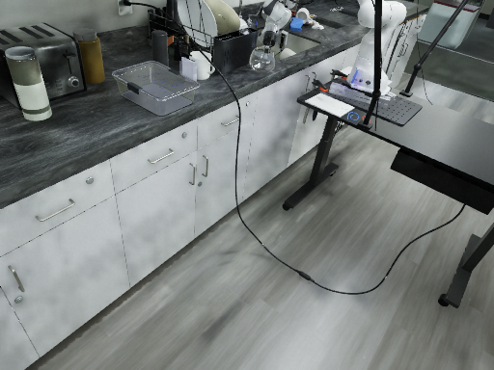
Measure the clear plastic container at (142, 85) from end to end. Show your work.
Real size ≈ 28.9 cm
Edges: (119, 69), (190, 104)
Size in pixels = sqrt((190 - 119)^2 + (104 - 69)^2) = 79 px
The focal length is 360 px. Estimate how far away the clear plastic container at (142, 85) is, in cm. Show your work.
Distance = focal length * real size / size in pixels = 360 * 28.9 / 79 = 131.7 cm
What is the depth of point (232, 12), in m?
1.49
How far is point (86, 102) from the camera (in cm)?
126.6
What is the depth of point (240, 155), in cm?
180.1
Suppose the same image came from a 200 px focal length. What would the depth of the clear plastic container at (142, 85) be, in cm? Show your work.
Distance = focal length * real size / size in pixels = 200 * 28.9 / 79 = 73.2 cm
